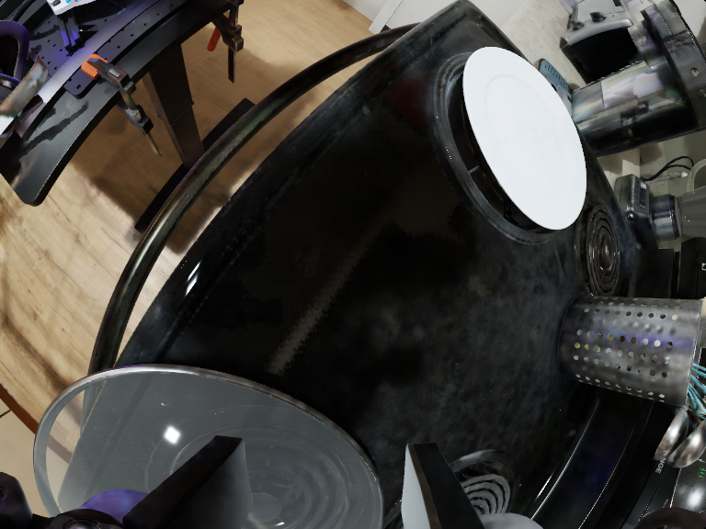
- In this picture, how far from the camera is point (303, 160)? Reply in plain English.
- It's about 20 cm away.
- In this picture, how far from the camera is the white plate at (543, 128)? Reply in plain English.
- It's about 29 cm away.
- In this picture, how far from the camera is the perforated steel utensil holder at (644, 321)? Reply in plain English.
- It's about 21 cm away.
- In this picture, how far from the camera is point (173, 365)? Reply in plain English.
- It's about 16 cm away.
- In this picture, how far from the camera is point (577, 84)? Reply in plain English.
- It's about 48 cm away.
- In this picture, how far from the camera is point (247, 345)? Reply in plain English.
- It's about 19 cm away.
